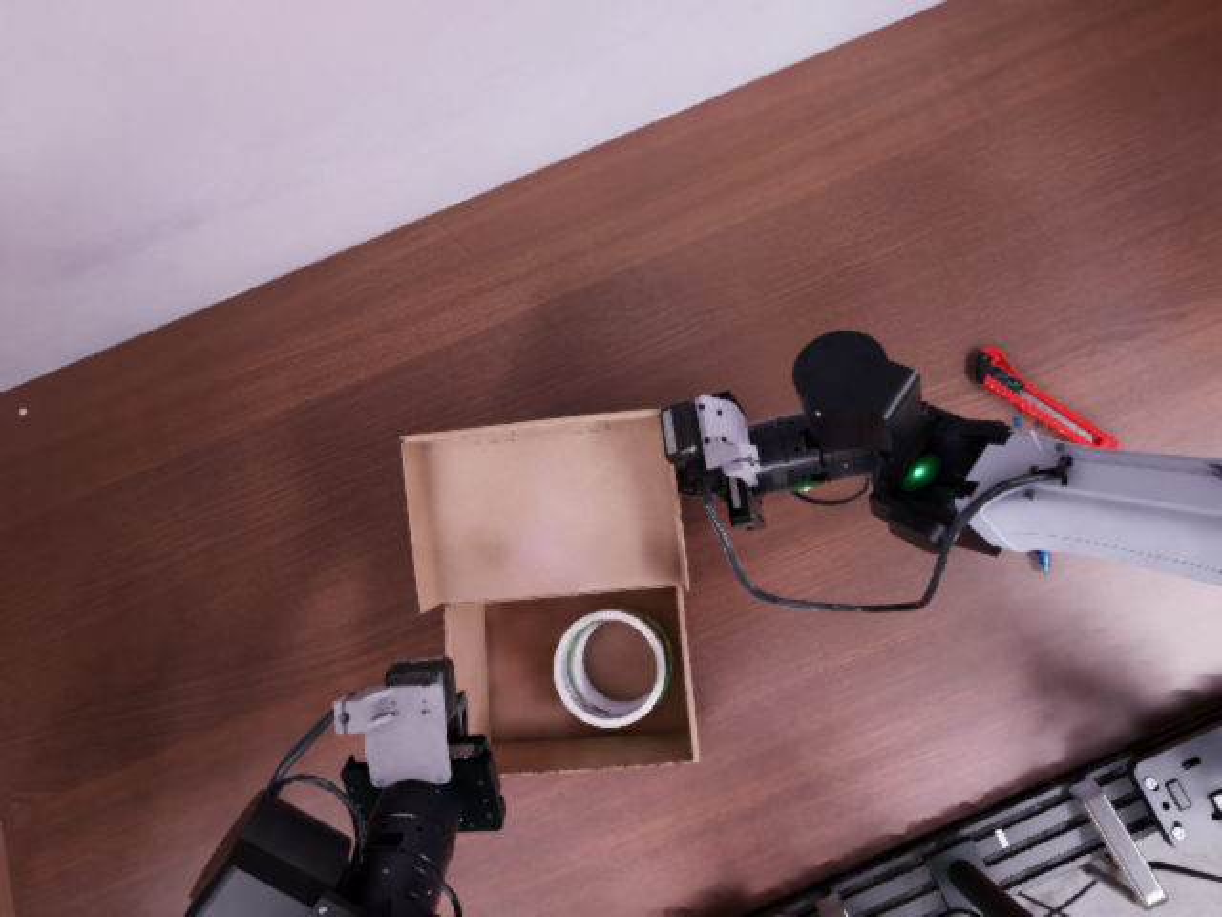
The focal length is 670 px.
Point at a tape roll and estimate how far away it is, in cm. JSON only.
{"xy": [642, 707], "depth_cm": 53.3}
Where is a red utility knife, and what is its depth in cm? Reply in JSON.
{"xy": [1053, 413], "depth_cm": 63.6}
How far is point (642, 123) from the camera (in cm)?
73.5
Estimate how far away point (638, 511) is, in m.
0.520
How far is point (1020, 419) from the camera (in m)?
0.644
